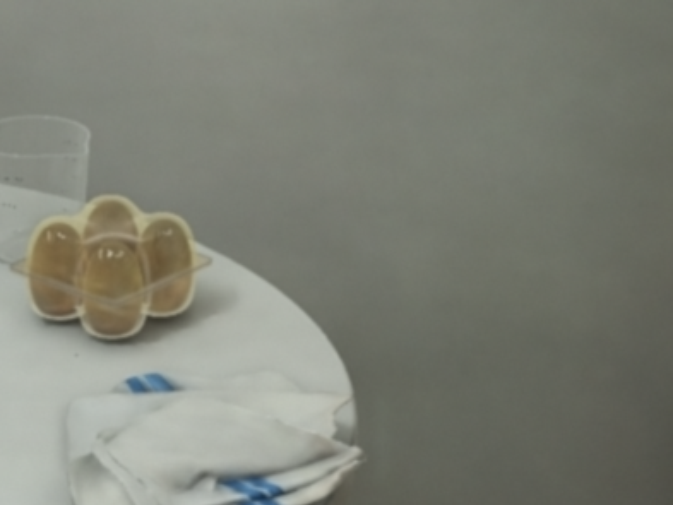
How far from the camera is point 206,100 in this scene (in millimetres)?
3209

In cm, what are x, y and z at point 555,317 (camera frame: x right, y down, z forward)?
(16.7, 4.9, 320.1)

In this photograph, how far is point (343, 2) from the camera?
315.1 centimetres

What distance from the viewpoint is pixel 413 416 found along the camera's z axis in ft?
10.706

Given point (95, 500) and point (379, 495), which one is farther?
point (379, 495)

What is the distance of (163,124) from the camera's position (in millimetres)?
3225

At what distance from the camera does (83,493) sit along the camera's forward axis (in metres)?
2.549

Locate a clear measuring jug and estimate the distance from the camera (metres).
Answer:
(23, 165), 2.893 metres

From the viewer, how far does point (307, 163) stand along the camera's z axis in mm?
3207

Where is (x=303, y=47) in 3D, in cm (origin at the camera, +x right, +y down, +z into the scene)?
(-2.5, -15.5, 317.2)

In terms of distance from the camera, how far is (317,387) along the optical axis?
9.011ft

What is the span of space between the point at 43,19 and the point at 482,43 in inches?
13.55

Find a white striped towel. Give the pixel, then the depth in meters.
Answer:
(173, 459), 2.581 meters

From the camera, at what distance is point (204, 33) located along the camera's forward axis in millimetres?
3189

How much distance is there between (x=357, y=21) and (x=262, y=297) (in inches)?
13.46

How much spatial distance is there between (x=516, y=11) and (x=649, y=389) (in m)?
0.314

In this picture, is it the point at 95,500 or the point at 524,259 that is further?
the point at 524,259

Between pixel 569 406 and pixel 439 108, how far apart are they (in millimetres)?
256
